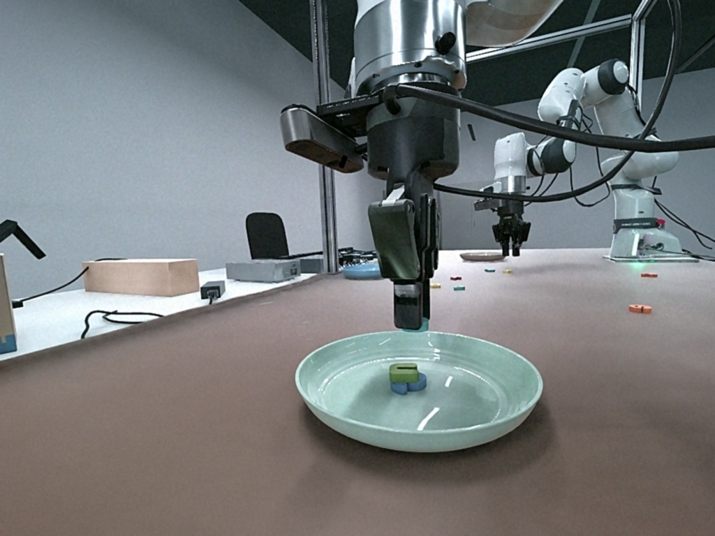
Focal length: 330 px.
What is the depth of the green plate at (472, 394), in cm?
25.2
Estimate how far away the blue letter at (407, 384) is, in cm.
28.5
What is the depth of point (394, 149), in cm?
24.3
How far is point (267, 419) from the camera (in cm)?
26.5
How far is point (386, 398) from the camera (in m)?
0.277
